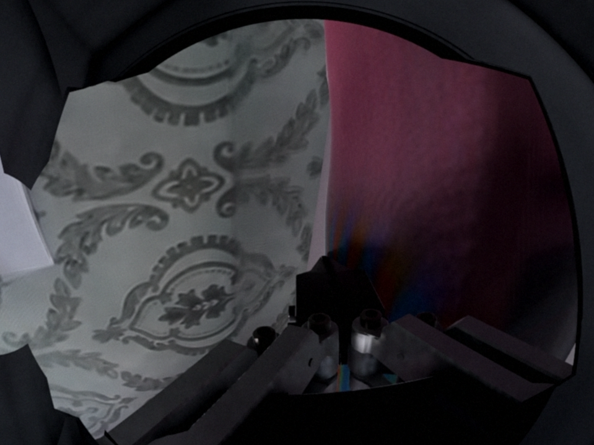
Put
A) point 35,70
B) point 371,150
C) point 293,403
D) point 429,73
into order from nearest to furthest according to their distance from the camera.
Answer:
point 35,70
point 293,403
point 429,73
point 371,150

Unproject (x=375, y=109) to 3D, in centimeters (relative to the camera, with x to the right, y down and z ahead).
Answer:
(2.5, -3.6, 7.9)

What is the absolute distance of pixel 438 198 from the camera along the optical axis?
6.7 cm

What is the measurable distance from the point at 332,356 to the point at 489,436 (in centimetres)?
4.2

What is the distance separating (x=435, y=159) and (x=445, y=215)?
1.5 centimetres

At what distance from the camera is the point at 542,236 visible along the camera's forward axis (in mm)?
58

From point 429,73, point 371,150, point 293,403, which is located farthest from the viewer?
point 371,150

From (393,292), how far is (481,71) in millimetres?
72

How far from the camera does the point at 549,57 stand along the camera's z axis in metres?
0.012

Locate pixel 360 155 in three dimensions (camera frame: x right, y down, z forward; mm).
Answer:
(22, -23, 89)

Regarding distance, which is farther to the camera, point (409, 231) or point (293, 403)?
point (409, 231)

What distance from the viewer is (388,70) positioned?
2.77 inches

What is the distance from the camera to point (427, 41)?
0.042ft

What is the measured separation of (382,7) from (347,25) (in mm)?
89

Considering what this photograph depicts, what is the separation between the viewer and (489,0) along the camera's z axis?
0.51 inches

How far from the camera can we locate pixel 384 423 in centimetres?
3.3

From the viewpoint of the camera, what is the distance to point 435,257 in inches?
2.78

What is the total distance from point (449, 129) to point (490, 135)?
0.011 m

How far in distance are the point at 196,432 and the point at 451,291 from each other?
7.3 cm

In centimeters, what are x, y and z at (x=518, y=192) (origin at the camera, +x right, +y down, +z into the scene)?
(5.7, -0.8, 5.4)

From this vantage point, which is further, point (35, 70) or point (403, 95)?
point (403, 95)

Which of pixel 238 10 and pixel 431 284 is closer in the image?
pixel 238 10

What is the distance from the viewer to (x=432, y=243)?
71mm
